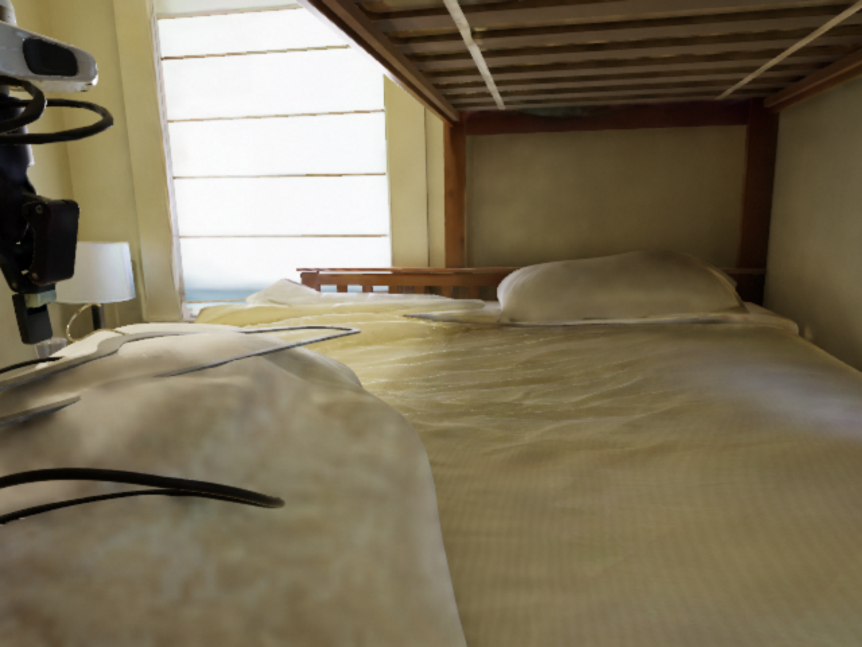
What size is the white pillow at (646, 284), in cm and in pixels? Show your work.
True size ≈ 66.9 cm
Edge pixels: (497, 295), (732, 279)
Apparent size = √((732 - 497)² + (295 - 279)²) = 236 px
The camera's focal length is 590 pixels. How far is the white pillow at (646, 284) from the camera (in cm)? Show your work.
Depth = focal length × true size / apparent size = 590 × 66.9 / 236 = 167.2 cm
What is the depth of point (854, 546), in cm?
53.2
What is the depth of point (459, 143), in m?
2.03
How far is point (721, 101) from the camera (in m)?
1.86
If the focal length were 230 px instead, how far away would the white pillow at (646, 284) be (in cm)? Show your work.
Depth = focal length × true size / apparent size = 230 × 66.9 / 236 = 65.2 cm
